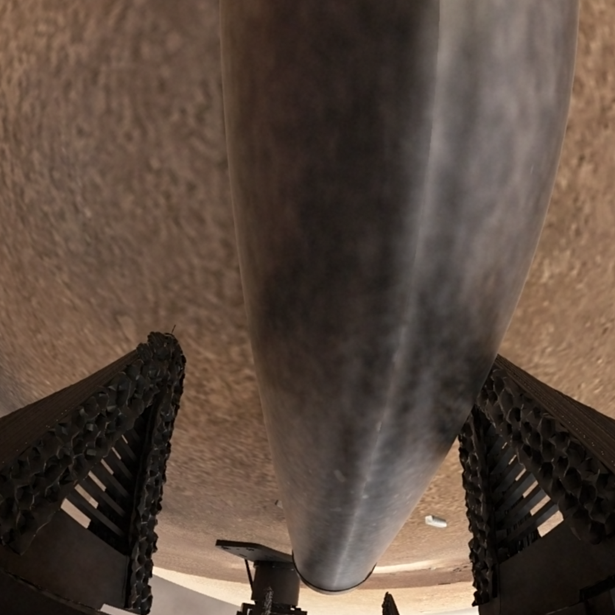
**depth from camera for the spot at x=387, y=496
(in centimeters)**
~8.1 cm.

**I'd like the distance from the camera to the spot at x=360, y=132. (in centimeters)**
~3.2 cm.

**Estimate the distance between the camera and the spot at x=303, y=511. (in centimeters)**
~10.1 cm.

